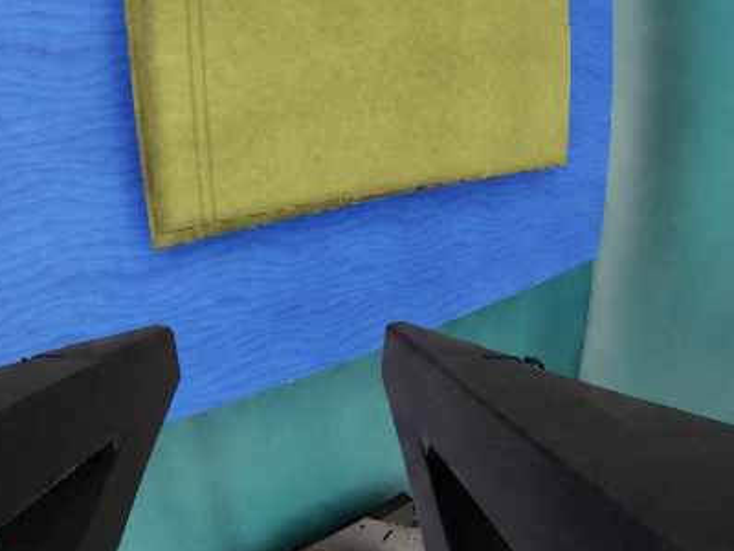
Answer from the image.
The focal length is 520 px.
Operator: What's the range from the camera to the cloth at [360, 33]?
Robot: 18 cm
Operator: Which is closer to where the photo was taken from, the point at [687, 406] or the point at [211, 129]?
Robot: the point at [211, 129]
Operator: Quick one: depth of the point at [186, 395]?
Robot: 20 cm
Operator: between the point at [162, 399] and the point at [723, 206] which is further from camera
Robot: the point at [723, 206]
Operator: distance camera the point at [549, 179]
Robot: 31 cm
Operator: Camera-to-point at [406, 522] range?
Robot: 41 cm
